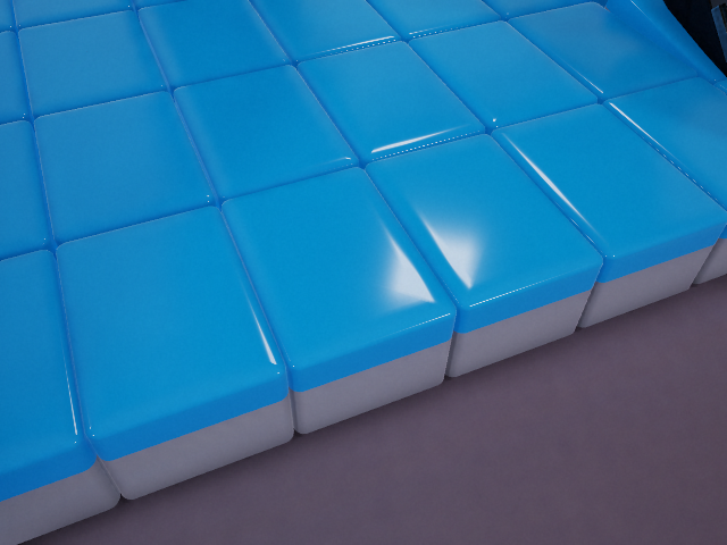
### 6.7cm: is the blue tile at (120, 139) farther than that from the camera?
Yes.

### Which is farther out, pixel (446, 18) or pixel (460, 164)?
Pixel (446, 18).

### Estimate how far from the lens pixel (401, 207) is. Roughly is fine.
15cm.

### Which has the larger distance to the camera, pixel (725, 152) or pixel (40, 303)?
Pixel (725, 152).

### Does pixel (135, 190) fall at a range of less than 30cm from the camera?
Yes.

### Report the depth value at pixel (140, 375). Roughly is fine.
12cm.

